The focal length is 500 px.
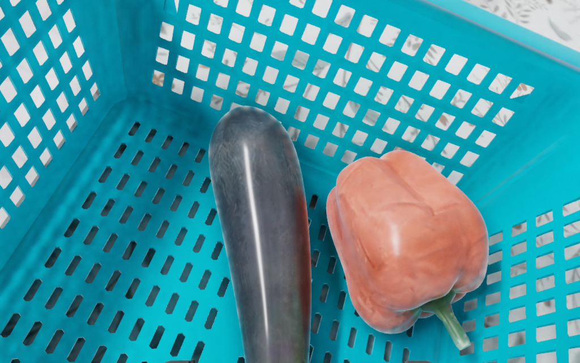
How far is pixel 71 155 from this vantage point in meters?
0.23

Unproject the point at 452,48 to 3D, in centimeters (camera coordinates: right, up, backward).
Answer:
(6.9, 5.6, -21.3)

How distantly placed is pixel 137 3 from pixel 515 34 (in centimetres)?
16.5

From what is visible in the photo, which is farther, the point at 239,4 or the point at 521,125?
the point at 239,4

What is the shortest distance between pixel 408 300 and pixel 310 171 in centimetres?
9.7

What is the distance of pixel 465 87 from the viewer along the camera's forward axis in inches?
8.76

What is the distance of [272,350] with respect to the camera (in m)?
0.19

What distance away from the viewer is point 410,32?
0.21 meters

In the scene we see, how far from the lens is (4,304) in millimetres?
198

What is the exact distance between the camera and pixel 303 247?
20.8 cm

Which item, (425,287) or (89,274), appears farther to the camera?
(89,274)

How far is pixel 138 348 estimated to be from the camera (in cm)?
20.3

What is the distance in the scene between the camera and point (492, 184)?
249 mm

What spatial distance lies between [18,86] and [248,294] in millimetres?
117

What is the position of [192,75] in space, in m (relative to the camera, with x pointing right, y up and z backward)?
(-0.049, 0.053, -0.249)

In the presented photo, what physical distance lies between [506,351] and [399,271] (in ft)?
0.19

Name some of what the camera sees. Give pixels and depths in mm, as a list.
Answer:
- blue plastic basket (537, 183): 232 mm
